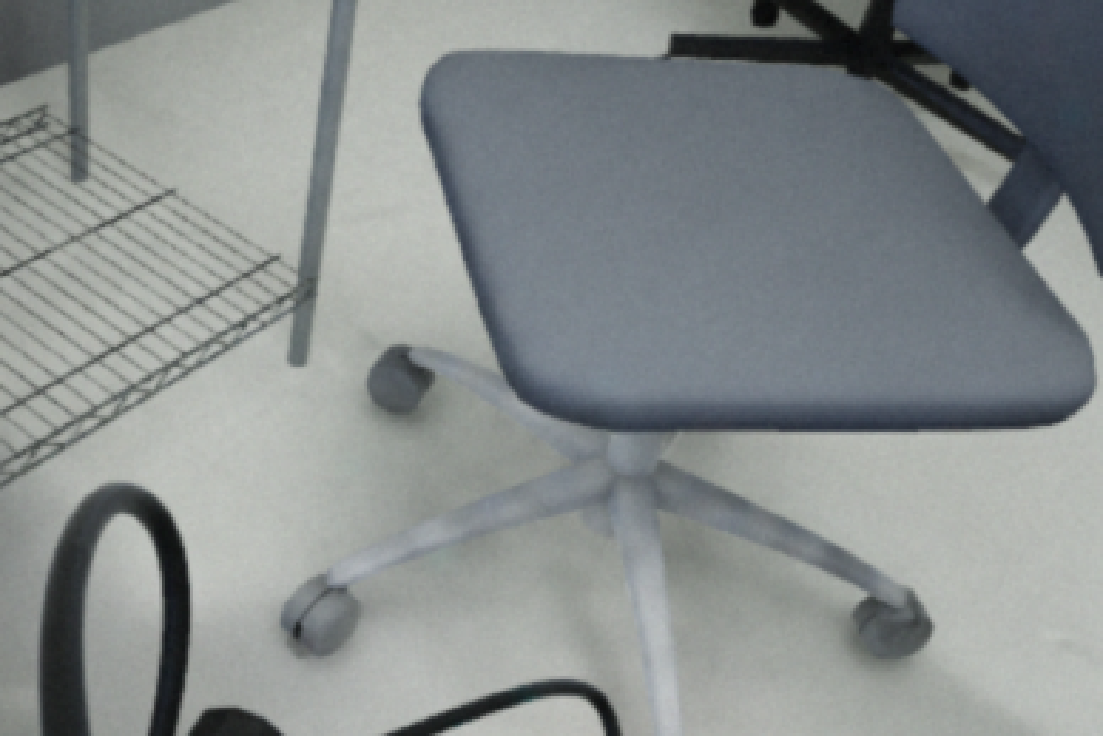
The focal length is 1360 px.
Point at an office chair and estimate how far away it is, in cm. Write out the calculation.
Location: (820, 291)
Opposite edges: (426, 71), (972, 431)
Span in pixels = √((972 − 426)² + (431 − 71)²) = 654 px
Actual span ≈ 54.8 cm
Distance from the camera = focal length × actual span ÷ span in pixels = 1360 × 54.8 ÷ 654 = 114.0 cm
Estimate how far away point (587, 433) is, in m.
1.378
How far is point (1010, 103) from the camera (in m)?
1.150
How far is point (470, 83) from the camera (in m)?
1.198
